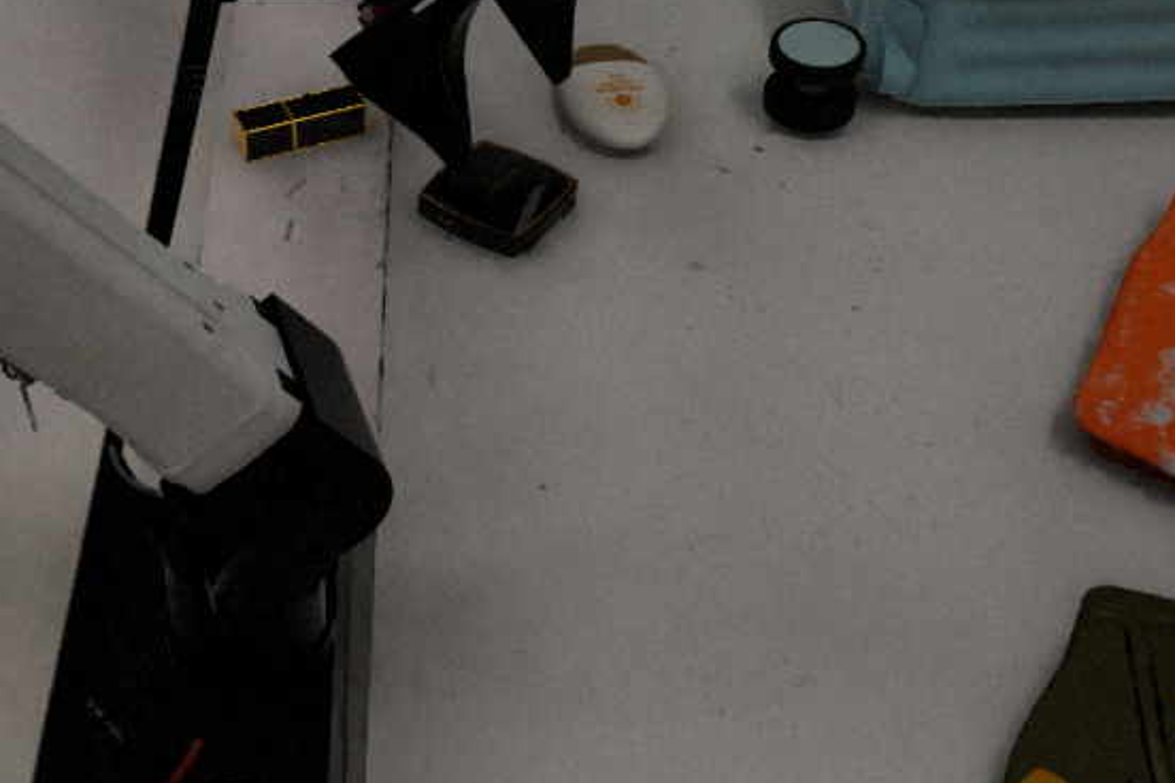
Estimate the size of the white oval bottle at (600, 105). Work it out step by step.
True size ≈ 5.9 cm
Edges: (564, 105), (667, 105)
Apparent size = 667 - 564 = 103 px
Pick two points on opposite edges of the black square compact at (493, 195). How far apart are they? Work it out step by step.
True size ≈ 7.1 cm
Edges: (440, 169), (555, 226)
Apparent size = sqrt((555 - 440)^2 + (226 - 169)^2) = 128 px
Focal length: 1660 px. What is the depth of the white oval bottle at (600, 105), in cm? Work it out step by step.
Depth = focal length * true size / apparent size = 1660 * 5.9 / 103 = 95.1 cm
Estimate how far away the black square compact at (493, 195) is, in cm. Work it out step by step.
Depth = focal length * true size / apparent size = 1660 * 7.1 / 128 = 92.1 cm
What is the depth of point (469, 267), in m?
0.882
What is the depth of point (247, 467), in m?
0.574
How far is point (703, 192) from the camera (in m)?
0.928
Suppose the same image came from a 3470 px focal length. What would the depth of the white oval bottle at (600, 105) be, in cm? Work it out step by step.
Depth = focal length * true size / apparent size = 3470 * 5.9 / 103 = 198.8 cm
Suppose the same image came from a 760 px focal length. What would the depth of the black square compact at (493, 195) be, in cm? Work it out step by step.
Depth = focal length * true size / apparent size = 760 * 7.1 / 128 = 42.2 cm
